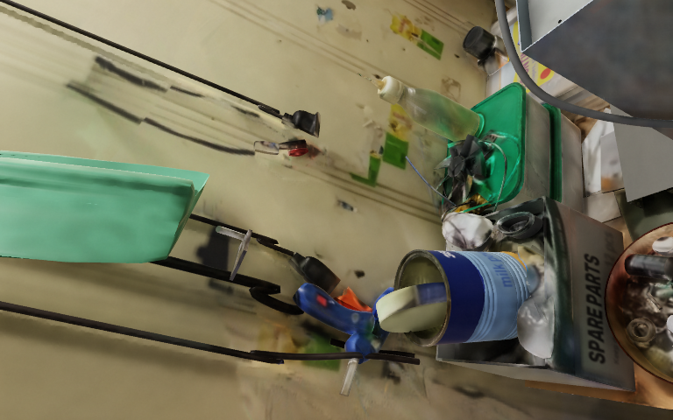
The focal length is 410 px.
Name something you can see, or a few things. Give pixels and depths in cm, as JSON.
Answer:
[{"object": "capacitor", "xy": [638, 269], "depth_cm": 44.0}, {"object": "dark grey collar", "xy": [532, 226], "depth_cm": 49.1}, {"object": "small ring", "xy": [631, 326], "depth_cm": 44.3}, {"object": "black fan blade", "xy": [464, 155], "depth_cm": 60.4}]

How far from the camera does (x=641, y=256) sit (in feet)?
1.45

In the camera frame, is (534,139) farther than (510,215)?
Yes

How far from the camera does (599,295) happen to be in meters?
0.47

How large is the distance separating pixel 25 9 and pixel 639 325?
29.40 inches

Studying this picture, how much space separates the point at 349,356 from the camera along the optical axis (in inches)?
18.20

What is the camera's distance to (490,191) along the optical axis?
55.8 cm

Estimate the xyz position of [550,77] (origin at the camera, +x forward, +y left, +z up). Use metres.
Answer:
(0.624, -0.325, 0.201)

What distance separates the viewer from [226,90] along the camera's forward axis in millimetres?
520

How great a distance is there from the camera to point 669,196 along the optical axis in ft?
1.59

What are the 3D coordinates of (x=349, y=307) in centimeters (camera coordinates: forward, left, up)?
(50.6, -1.6, -12.0)

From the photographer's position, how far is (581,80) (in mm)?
317

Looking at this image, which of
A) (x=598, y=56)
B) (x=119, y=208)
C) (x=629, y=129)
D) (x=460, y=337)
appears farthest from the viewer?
(x=629, y=129)

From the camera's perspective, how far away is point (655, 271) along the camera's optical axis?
0.42 meters

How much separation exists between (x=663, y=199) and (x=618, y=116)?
23.0 centimetres

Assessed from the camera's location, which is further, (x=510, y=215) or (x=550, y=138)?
(x=550, y=138)

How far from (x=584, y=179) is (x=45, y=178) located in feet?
2.08

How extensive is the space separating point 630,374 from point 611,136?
315 mm
